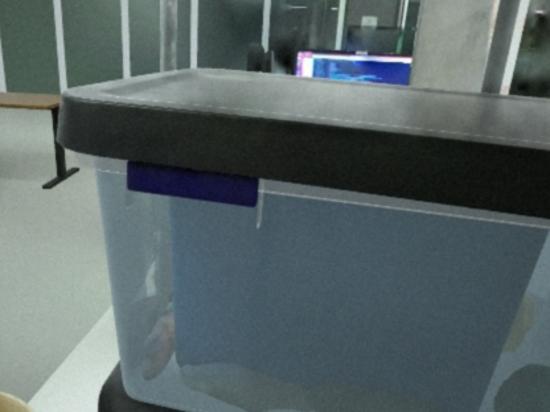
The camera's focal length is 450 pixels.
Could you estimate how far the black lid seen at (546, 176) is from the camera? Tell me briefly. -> The depth is 11.3 inches.
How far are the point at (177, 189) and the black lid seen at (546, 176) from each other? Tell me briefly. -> They're about 9.1 inches apart.
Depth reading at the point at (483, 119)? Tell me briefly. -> I'd estimate 16.4 inches.
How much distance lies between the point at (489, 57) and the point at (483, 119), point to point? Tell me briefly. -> It's about 12.7 inches.
